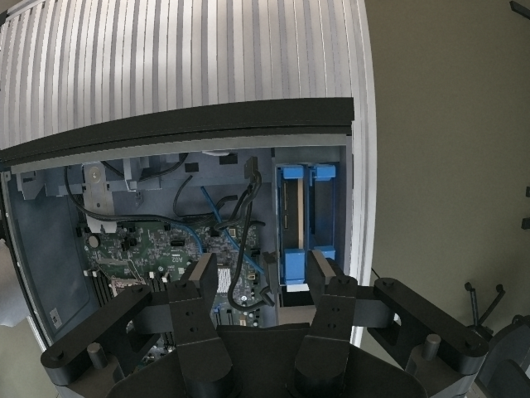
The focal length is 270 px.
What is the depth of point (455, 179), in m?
1.230
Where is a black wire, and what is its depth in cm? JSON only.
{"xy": [258, 179], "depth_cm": 18.3}
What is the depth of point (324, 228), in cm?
34.0
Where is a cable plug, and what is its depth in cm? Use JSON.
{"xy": [248, 172], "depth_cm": 20.0}
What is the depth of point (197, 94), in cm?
38.1
